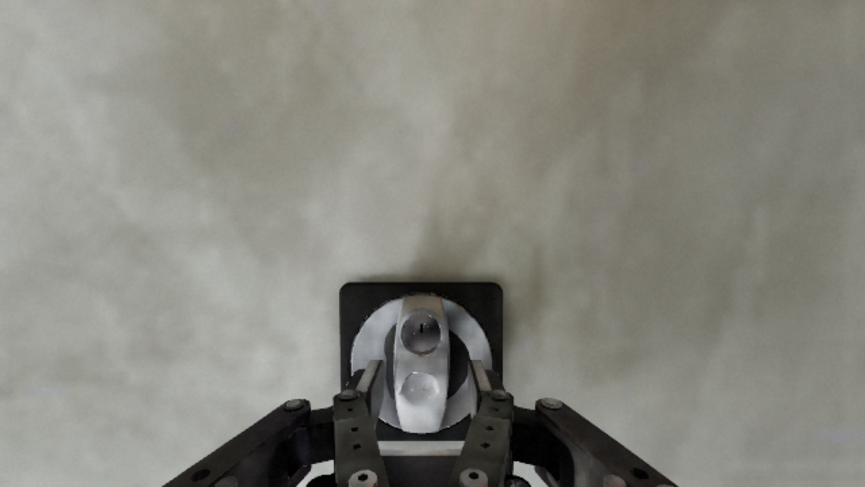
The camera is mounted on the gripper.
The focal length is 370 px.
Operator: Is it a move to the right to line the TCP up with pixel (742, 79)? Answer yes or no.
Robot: Yes.
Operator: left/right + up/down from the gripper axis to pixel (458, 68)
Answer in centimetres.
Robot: It's 1.7 cm to the right and 15.8 cm up.
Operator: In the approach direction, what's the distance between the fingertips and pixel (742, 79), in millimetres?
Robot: 17 mm.
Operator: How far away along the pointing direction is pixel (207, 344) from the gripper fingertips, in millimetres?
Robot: Approx. 14 mm.
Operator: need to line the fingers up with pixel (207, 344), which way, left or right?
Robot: Easy: left.
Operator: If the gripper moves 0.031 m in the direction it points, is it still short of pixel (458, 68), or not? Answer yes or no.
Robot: No.
